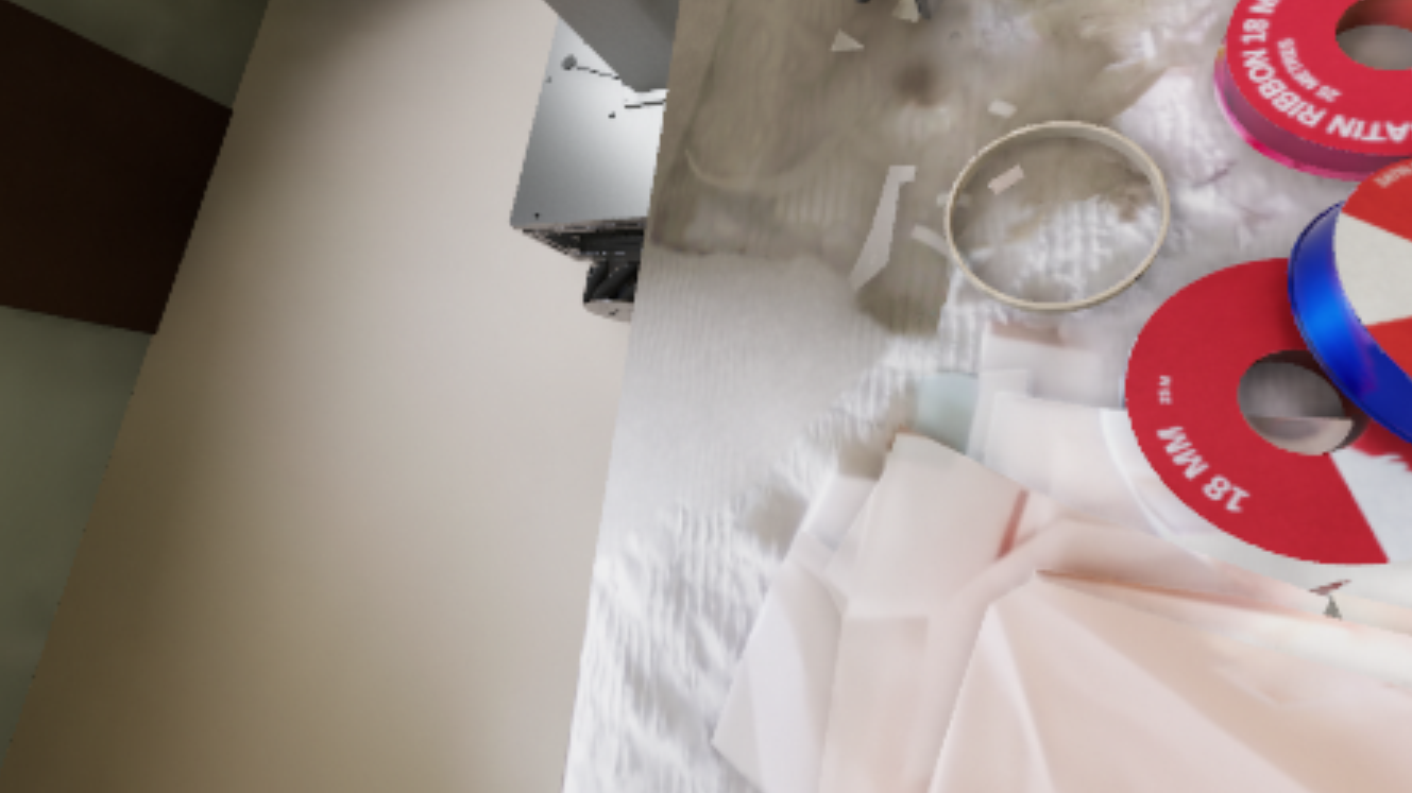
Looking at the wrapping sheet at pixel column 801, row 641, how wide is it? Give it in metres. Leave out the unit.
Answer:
0.039
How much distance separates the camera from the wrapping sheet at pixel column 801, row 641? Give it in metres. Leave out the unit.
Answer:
0.231
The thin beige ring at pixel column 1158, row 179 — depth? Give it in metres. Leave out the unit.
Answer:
0.226
